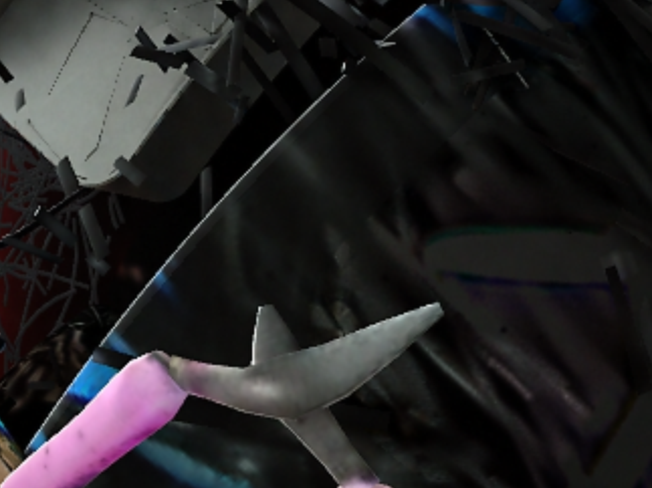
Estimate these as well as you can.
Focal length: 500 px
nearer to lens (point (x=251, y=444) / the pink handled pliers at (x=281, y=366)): The pink handled pliers at (x=281, y=366).
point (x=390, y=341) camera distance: 10cm.
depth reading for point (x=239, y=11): 21cm.
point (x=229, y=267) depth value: 21cm.
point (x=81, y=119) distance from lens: 46cm.
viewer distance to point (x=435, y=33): 20cm.
